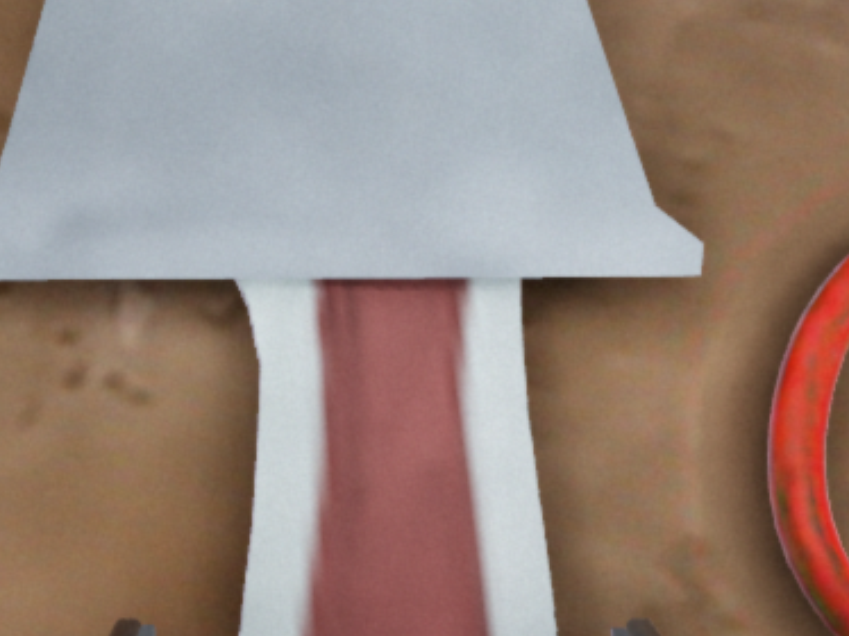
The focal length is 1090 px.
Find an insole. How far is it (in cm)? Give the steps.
Pixel: (389, 450)
Edges: (254, 505), (539, 498)
Size in pixels = √((539 - 254)² + (505 - 498)²) = 285 px
Physical size ≈ 4.7 cm
Distance from the camera = focal length · physical size / size in pixels = 1090 · 4.7 / 285 = 18.0 cm
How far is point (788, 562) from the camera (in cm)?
18.7
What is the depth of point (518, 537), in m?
0.181
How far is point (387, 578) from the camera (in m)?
0.180
